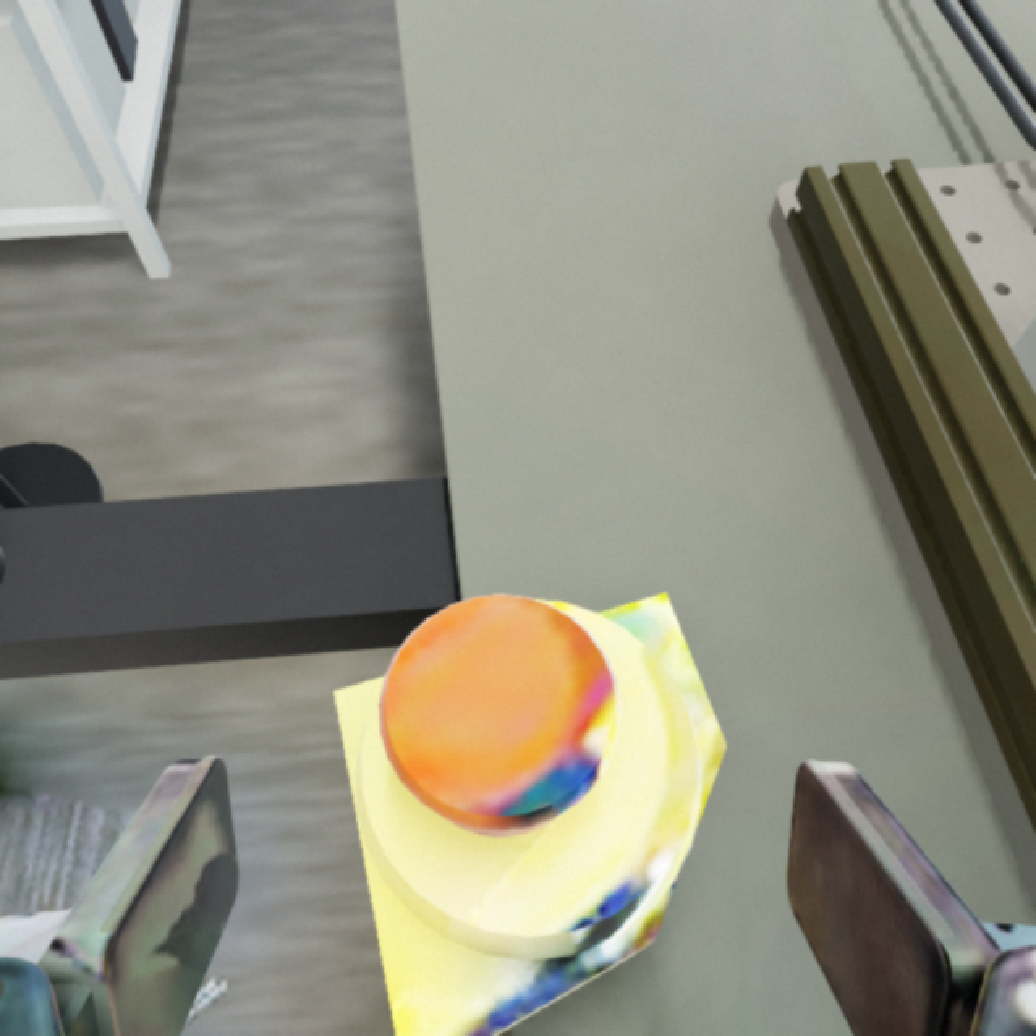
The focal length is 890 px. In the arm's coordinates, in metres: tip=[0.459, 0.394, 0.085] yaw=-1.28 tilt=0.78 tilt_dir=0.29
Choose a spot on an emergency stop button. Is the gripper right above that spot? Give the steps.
Emergency stop button: at (467, 808)
Where the gripper would land: (514, 798)
Gap right in the image ≈ -0.008 m
Gap up in the image ≈ -0.001 m
Image right, in the arm's axes = (cos(yaw), sin(yaw)) = (cos(-1.28), sin(-1.28)) = (0.287, -0.958)
Image up, in the arm's axes = (-sin(yaw), cos(yaw)) = (0.958, 0.287)
Move = gap right × image right + gap up × image up = -0.008 × (0.287, -0.958) + (-0.001) × (0.958, 0.287) = (-0.003, 0.007) m
Target = tip + move = (0.459, 0.394) + (-0.003, 0.007) = (0.456, 0.401) m
Distance to move = √((-0.003)² + 0.007²) = 0.008 m
Lined up (within 0.02 m)? 0.008 < 0.02, so yes
